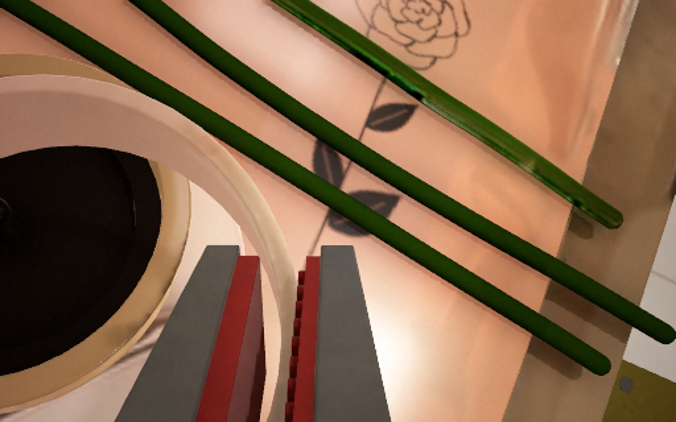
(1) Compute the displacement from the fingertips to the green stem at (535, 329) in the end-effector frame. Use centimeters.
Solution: 7.4 cm right, 7.7 cm down, 10.9 cm forward
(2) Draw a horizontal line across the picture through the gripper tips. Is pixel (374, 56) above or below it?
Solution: above
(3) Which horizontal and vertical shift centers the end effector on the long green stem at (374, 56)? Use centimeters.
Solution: 2.1 cm right, 0.1 cm up
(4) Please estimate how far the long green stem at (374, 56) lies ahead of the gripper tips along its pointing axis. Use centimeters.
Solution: 16.3 cm
